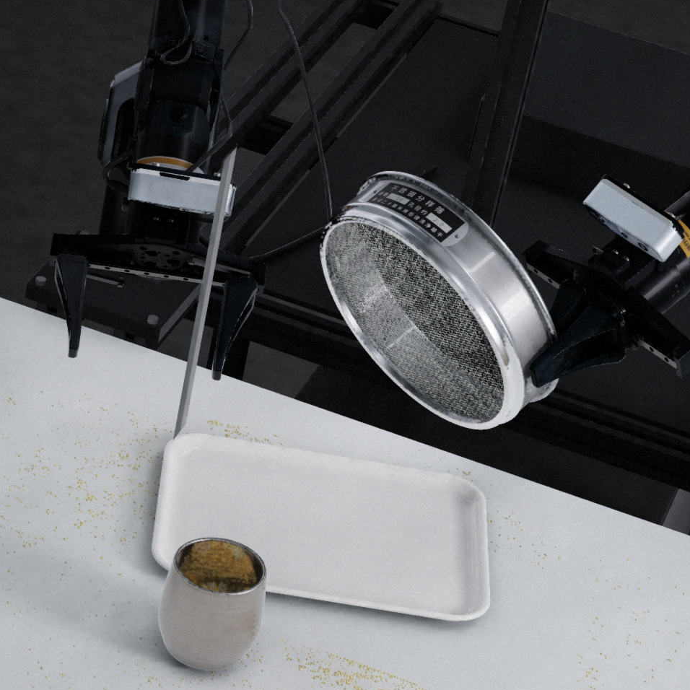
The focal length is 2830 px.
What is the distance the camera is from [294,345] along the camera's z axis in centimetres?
252.6

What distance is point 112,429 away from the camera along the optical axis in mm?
2284

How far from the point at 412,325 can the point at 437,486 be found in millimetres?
246

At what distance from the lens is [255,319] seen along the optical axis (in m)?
2.526

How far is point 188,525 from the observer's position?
2.186m

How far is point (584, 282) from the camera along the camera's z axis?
204.6 cm

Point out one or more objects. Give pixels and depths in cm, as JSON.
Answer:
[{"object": "silver sieve", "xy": [420, 199], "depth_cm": 201.7}, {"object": "white tray", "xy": [302, 525], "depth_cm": 221.4}, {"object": "metal cup", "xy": [232, 618], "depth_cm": 200.8}]

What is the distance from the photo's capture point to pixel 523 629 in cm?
215.9

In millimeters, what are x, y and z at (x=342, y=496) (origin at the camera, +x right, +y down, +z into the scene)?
(-2, 120, 2259)

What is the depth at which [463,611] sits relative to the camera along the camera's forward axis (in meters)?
2.157

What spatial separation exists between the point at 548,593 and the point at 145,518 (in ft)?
1.042

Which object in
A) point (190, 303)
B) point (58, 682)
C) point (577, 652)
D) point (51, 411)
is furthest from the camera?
point (190, 303)

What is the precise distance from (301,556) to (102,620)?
18.3 cm

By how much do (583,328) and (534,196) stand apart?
2.594ft

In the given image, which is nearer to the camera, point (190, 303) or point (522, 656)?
point (522, 656)

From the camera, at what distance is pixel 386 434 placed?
2.353 metres

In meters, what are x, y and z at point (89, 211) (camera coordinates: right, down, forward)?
(-0.369, -0.194, 4.101)

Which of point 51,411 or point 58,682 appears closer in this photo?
point 58,682
